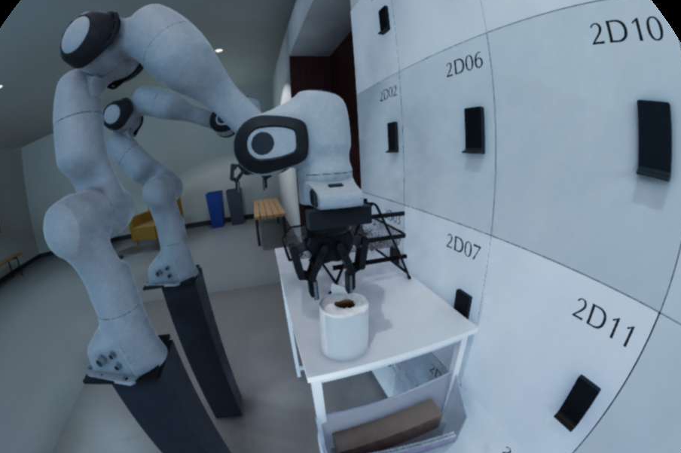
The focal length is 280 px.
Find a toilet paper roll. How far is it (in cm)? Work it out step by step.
Pixel: (350, 326)
Opposite edges: (320, 322), (368, 322)
Span in the image = 368 - 320 = 48 px
True span ≈ 9.1 cm
Distance from the camera = focal length * true span / span in the image = 280 * 9.1 / 48 = 53.1 cm
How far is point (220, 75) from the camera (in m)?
0.382
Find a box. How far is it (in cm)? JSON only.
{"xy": [409, 421], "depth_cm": 56.9}
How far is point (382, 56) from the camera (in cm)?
79.7
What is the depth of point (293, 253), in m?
0.442
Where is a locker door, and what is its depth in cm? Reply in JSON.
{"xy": [598, 220], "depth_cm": 28.1}
